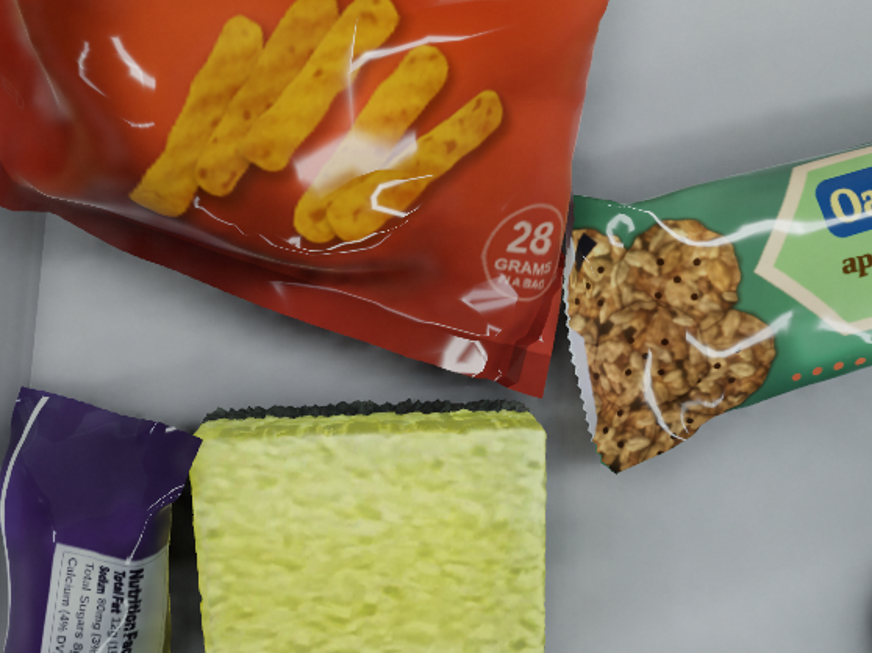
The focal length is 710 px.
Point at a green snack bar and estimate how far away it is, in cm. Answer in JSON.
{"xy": [754, 310], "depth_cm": 12.9}
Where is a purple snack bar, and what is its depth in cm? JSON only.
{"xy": [110, 556], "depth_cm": 13.0}
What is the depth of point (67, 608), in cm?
13.1
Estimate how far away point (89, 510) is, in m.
0.133
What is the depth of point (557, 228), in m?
0.124
